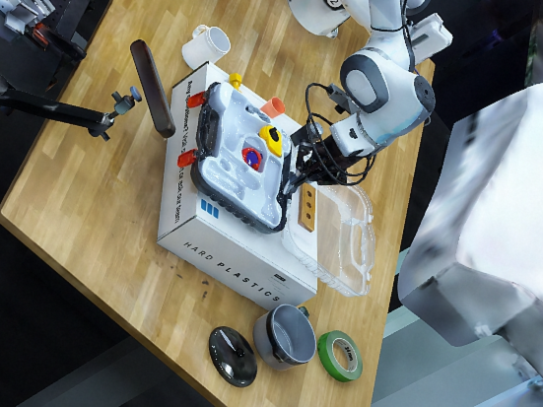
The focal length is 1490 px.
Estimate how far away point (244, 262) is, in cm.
287.8
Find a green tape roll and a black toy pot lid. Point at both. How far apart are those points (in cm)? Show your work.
Green tape roll: at (347, 345), depth ≈ 309.2 cm
Black toy pot lid: at (229, 343), depth ≈ 282.9 cm
Offset across the image ≈ 24.8 cm
Depth offset = 309.2 - 282.9 = 26.3 cm
Distance = sqrt(offset across the image^2 + depth offset^2) = sqrt(24.8^2 + 26.3^2) = 36.1 cm
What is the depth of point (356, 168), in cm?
350.8
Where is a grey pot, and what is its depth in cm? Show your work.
Location: (275, 345)
Edges: (274, 308), (295, 366)
Size in pixels = sqrt((295 - 274)^2 + (366 - 308)^2) = 62 px
Physical size ≈ 11.9 cm
Depth = focal length * physical size / size in pixels = 1490 * 11.9 / 62 = 286.0 cm
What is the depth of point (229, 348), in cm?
282.0
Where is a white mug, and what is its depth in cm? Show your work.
Location: (195, 56)
Edges: (187, 63), (221, 30)
Size in pixels = sqrt((221 - 187)^2 + (63 - 30)^2) = 47 px
Physical size ≈ 10.5 cm
Depth = focal length * physical size / size in pixels = 1490 * 10.5 / 47 = 332.9 cm
